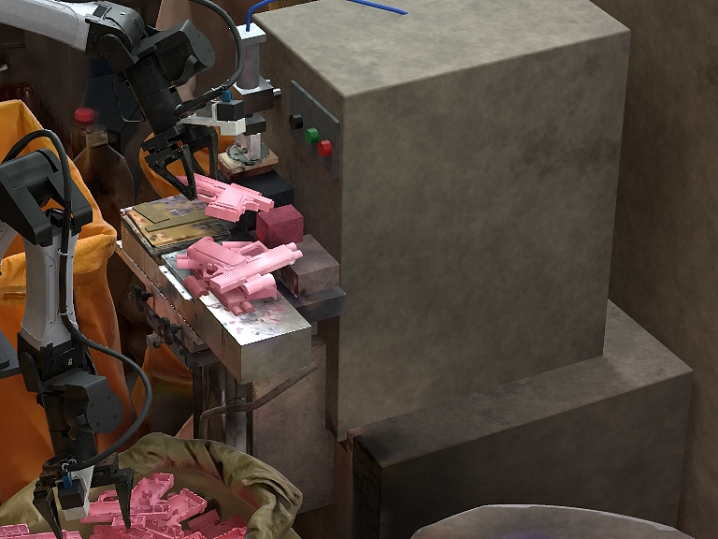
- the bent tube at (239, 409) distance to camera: 3.49 m.
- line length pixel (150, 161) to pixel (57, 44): 1.52 m.
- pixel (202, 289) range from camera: 3.47 m.
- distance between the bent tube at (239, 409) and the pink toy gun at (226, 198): 0.31 m.
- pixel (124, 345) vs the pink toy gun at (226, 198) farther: Pixel (124, 345).
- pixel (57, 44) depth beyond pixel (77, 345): 1.64 m.
